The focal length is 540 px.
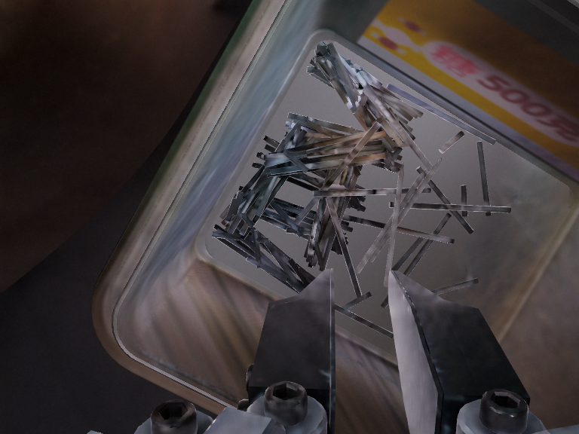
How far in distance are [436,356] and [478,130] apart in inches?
8.35

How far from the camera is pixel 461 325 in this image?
89 mm

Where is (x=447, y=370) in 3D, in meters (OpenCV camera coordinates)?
(0.023, 0.022, 0.076)

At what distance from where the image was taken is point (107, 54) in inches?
5.72

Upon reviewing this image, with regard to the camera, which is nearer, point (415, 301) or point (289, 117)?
point (415, 301)

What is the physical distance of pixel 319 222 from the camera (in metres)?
0.26

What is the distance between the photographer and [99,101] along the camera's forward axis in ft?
0.51

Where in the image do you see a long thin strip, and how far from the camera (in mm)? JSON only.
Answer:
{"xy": [451, 120], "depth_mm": 266}

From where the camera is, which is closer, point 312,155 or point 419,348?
point 419,348

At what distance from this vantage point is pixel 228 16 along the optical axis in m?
0.19

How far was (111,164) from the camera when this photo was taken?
0.18 m

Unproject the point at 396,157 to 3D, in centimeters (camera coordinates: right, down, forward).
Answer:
(5.3, -2.9, 26.5)

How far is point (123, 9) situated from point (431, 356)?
0.382ft

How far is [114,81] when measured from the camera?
0.15m

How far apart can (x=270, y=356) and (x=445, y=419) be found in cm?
2.6

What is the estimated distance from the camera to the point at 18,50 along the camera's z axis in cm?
12.0

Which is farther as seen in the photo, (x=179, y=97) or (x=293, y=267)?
(x=293, y=267)
